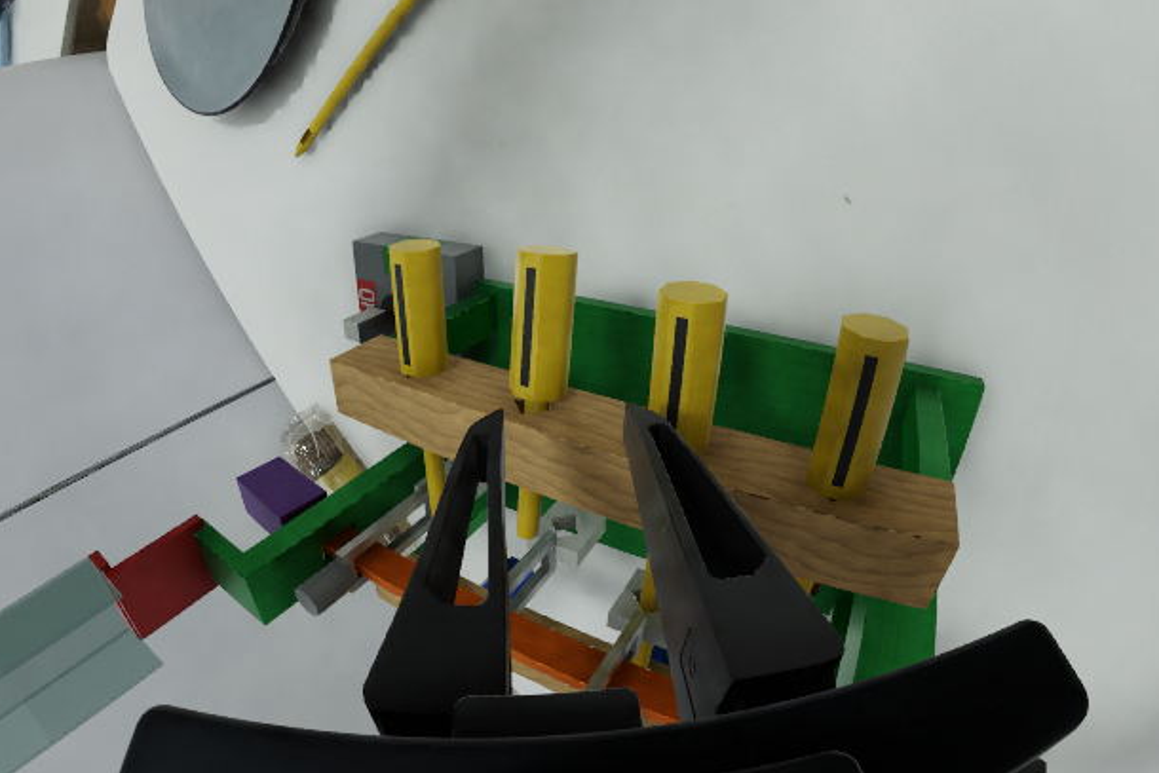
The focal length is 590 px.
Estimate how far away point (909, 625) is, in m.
0.140
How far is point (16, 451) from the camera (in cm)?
27.6
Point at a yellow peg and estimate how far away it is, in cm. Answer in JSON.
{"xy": [551, 323], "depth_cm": 16.0}
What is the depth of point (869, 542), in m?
0.114
